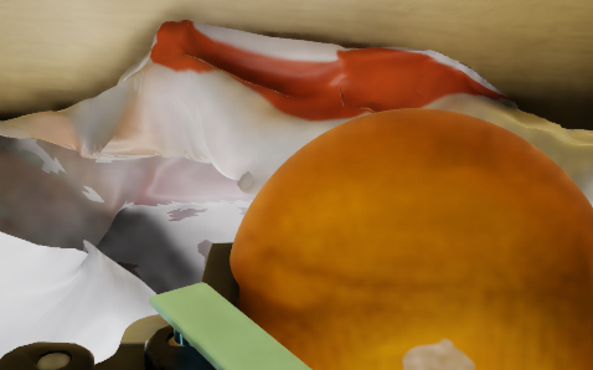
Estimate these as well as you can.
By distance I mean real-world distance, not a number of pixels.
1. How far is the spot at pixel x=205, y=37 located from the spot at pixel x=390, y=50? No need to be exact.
approx 7 cm
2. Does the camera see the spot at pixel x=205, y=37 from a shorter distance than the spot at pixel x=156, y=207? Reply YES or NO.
YES
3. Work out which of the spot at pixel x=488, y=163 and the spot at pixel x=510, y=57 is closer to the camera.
Pretty sure it's the spot at pixel x=488, y=163.
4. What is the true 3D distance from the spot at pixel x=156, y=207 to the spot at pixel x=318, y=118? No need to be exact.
roughly 10 cm
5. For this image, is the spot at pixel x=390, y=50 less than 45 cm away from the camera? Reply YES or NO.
YES
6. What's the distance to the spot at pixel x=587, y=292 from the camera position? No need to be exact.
Roughly 13 cm from the viewpoint.
